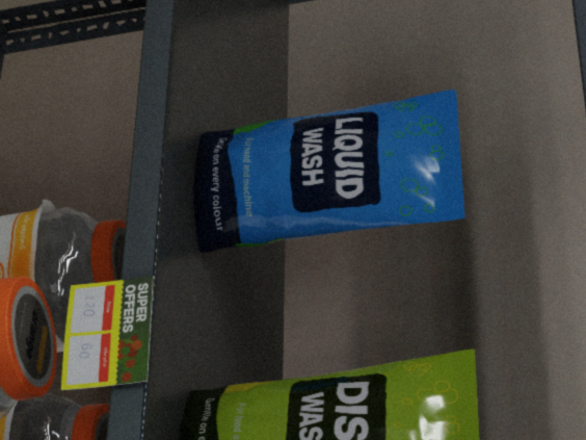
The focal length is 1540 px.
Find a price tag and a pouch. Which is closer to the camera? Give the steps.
Price tag: at (118, 339), depth ≈ 121.0 cm
Pouch: at (414, 183), depth ≈ 136.2 cm
Depths: 121.0 < 136.2
Closer to the camera: price tag
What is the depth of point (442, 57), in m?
2.339
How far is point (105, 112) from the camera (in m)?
2.425
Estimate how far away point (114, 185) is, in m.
2.334
